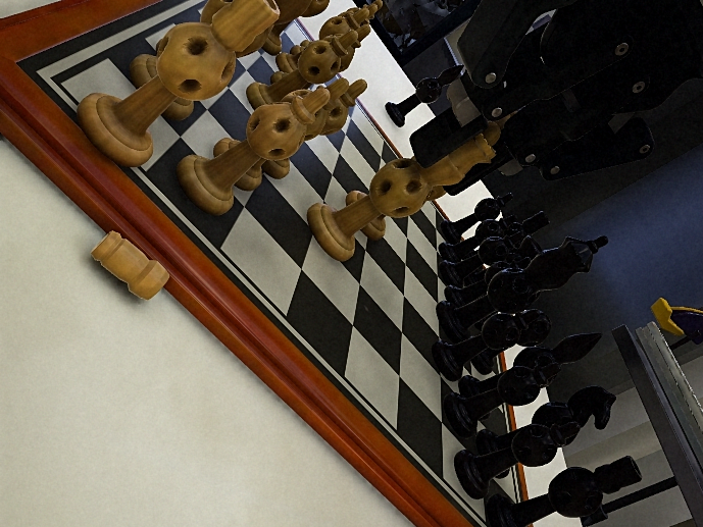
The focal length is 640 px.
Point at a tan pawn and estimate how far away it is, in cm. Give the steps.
Location: (327, 62)
Opposite edges: (247, 97), (349, 46)
Size in pixels = sqrt((349 - 247)**2 + (97 - 46)**2) = 114 px
Real size ~ 6.3 cm
Distance from the camera = focal length * real size / size in pixels = 640 * 6.3 / 114 = 35.4 cm
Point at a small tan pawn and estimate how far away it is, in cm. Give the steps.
Location: (284, 127)
Opposite edges: (187, 196), (327, 101)
Size in pixels = sqrt((327 - 187)**2 + (196 - 101)**2) = 169 px
Real size ~ 6.6 cm
Distance from the camera = focal length * real size / size in pixels = 640 * 6.6 / 169 = 25.0 cm
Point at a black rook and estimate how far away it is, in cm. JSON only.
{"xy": [584, 492], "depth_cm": 32.3}
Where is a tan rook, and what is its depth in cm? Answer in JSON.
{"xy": [190, 48], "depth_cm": 20.8}
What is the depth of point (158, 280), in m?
0.213
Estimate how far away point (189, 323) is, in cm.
23.7
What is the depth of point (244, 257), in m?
0.268
